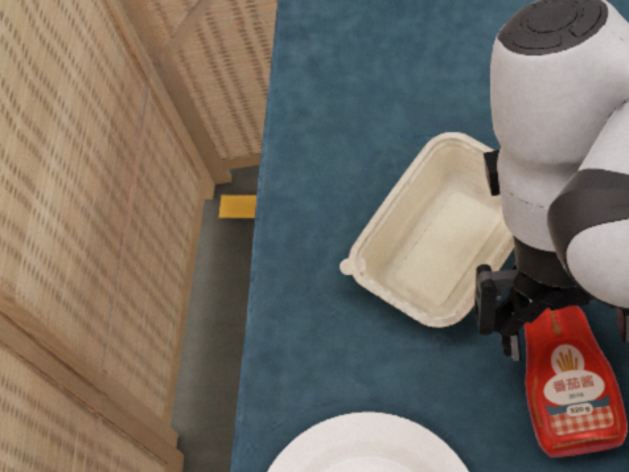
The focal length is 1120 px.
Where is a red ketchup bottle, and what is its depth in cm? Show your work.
Position in the image: (558, 357)
Edge pixels: (525, 392), (613, 370)
Size in the image = √((613 − 525)² + (392 − 370)²) = 91 px
Real size ≈ 7.8 cm
Distance = focal length × real size ÷ size in the image = 1120 × 7.8 ÷ 91 = 96.0 cm
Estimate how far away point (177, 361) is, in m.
1.833
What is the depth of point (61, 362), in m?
1.338
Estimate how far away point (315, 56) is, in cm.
121.9
